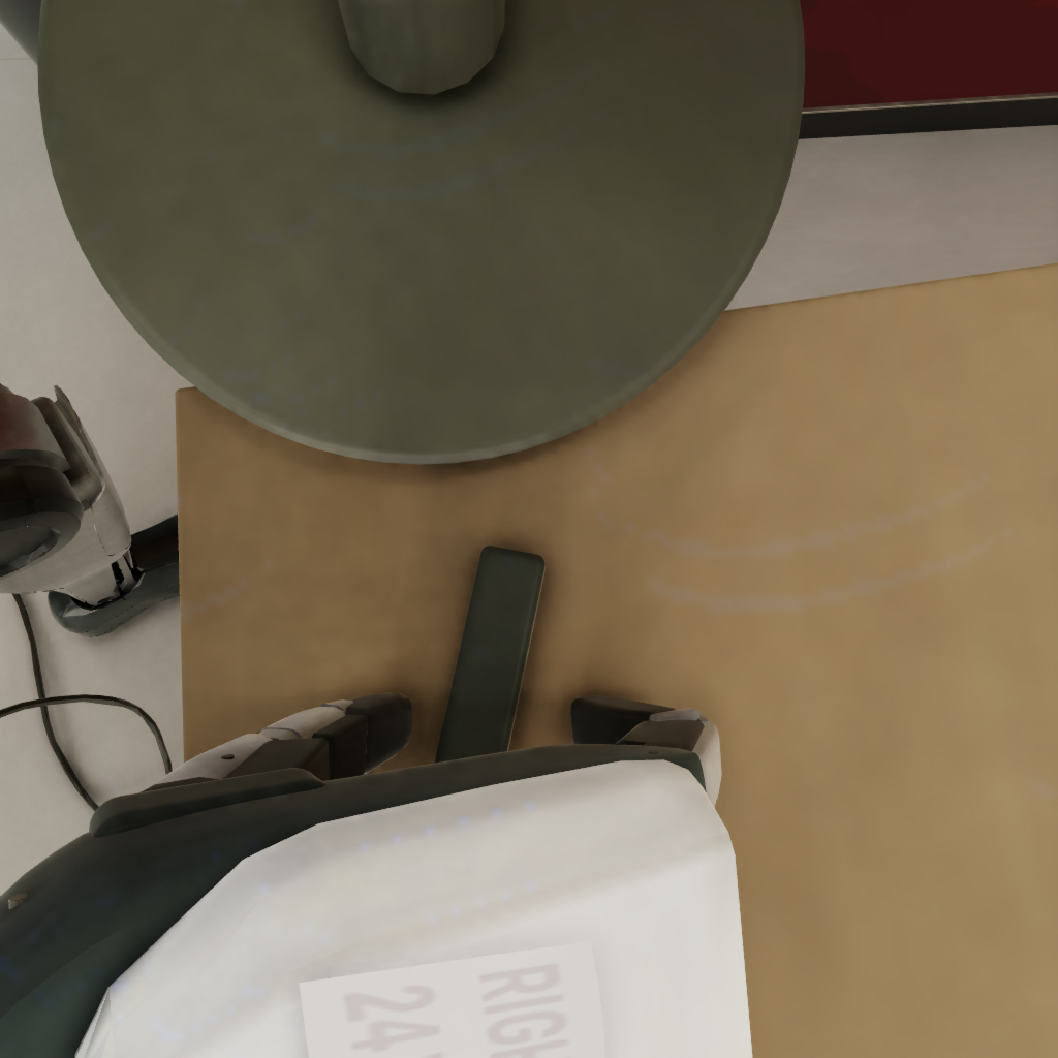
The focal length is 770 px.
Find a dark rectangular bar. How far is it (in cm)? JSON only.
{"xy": [509, 581], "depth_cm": 22.8}
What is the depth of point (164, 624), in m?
0.721
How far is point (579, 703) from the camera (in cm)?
21.7
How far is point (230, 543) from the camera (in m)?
0.246
